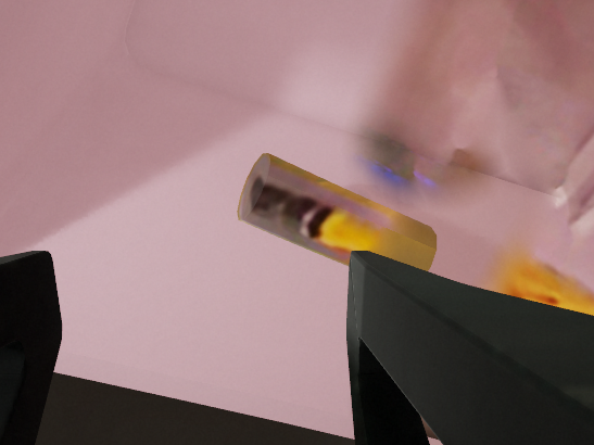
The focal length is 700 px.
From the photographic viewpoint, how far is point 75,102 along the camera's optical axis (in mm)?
565

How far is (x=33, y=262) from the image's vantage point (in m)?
0.091

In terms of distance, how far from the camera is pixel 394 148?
708 mm

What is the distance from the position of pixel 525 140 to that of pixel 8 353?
2.240 ft

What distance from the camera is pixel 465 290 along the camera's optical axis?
6.3 cm

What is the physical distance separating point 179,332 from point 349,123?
29.7 centimetres

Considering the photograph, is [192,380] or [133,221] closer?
[192,380]

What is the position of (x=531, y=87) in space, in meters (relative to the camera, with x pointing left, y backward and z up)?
(-0.222, -0.671, 0.128)

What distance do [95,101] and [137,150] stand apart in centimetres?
5.6

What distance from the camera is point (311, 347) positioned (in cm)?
52.3

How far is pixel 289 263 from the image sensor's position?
1.860 ft

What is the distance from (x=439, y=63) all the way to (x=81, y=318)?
39.2 centimetres

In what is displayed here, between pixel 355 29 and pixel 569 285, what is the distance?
12.21 inches

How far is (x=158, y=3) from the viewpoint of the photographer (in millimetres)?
610

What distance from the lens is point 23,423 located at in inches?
3.45

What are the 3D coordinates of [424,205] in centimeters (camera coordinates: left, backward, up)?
(-12.0, -66.9, 1.6)

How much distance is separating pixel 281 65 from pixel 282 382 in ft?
0.987

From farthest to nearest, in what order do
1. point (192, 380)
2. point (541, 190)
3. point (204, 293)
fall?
1. point (541, 190)
2. point (204, 293)
3. point (192, 380)

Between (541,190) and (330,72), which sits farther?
(541,190)

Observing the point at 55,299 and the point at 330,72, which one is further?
the point at 330,72

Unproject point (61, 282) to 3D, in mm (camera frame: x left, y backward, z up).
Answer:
(164, -486, -42)

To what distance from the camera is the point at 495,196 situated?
71.7cm

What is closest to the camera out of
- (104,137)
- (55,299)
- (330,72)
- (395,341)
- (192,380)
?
(395,341)
